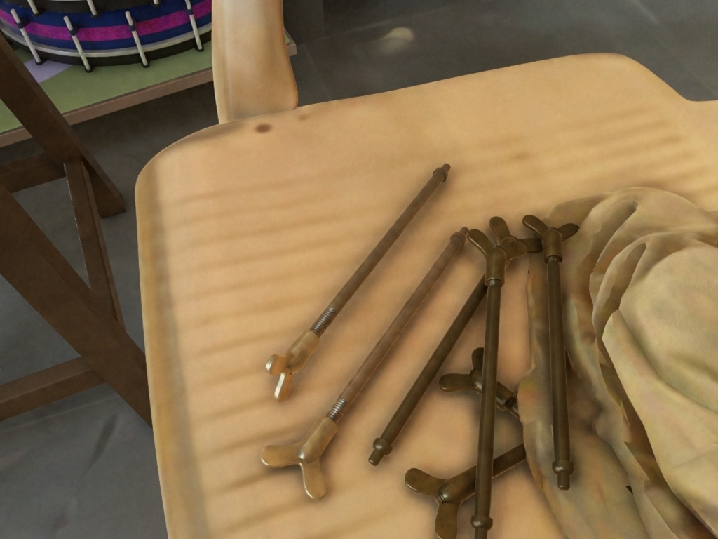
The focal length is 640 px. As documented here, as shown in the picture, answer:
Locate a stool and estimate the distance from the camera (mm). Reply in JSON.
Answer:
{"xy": [98, 315], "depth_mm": 570}

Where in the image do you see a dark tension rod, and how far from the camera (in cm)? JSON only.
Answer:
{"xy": [442, 349], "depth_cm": 29.9}

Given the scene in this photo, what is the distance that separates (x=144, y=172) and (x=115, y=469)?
43.0 centimetres

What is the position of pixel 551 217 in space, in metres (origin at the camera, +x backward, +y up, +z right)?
(-0.355, 0.029, 0.107)

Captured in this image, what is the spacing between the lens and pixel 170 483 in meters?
0.274

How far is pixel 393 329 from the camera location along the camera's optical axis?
0.304 metres

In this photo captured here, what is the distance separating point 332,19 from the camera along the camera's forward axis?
3.789 ft

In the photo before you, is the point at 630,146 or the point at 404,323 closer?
the point at 404,323

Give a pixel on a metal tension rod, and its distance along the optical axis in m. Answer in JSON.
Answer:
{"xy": [399, 325], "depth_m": 0.306}

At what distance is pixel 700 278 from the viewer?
0.252m

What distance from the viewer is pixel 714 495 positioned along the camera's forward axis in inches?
8.92

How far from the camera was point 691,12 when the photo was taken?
112.9cm

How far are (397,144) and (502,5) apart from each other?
90.9cm

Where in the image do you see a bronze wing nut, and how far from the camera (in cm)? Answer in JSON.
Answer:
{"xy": [273, 456], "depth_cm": 26.6}

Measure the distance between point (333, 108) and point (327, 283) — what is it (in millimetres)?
125

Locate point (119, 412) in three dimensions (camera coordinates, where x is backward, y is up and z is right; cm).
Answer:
(-71.9, -16.1, -27.0)

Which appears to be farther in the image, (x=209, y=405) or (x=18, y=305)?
(x=18, y=305)

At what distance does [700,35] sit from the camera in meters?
1.090

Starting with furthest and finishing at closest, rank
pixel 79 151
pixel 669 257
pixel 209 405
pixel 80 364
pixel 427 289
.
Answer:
1. pixel 79 151
2. pixel 80 364
3. pixel 427 289
4. pixel 209 405
5. pixel 669 257

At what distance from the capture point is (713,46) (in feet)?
3.513

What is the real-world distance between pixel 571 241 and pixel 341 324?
0.433 ft
